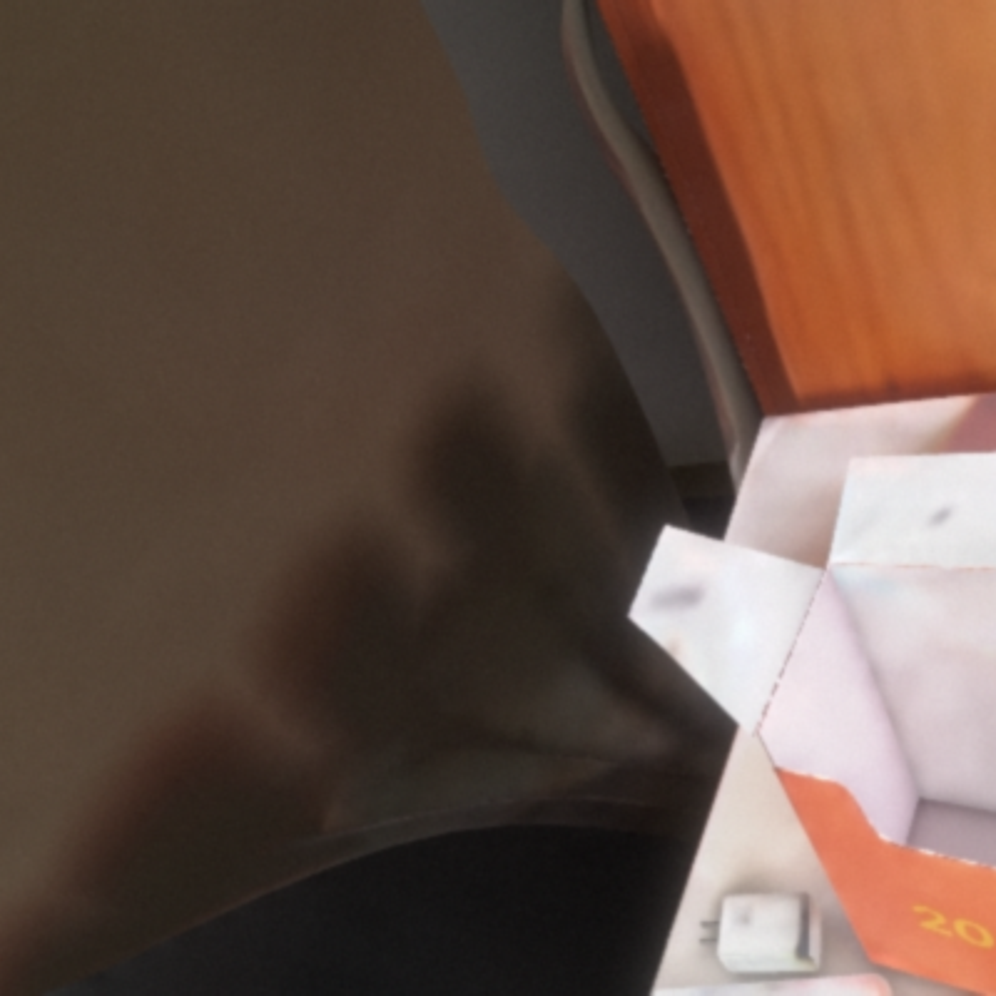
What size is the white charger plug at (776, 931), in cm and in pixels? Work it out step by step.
Physical size ≈ 6.2 cm
Opposite edges: (720, 931), (819, 931)
Size in the image = 819 − 720 = 99 px
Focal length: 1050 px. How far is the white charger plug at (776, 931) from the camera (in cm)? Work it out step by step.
Distance = focal length × physical size / size in the image = 1050 × 6.2 / 99 = 65.8 cm
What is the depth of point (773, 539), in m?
0.807
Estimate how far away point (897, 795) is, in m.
0.686
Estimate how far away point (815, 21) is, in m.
0.716
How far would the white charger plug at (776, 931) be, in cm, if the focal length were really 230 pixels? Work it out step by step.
Distance = focal length × physical size / size in the image = 230 × 6.2 / 99 = 14.4 cm
